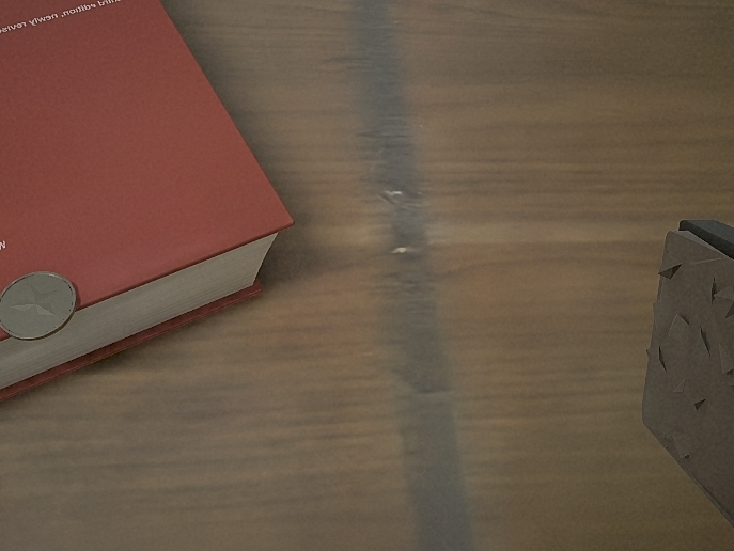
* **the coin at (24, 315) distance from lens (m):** 0.222
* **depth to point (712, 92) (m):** 0.353
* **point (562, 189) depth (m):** 0.314
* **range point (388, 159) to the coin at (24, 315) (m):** 0.163
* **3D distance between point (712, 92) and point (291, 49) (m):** 0.206
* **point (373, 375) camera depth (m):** 0.261
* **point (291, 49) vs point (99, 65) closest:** point (99, 65)
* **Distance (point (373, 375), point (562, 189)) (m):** 0.122
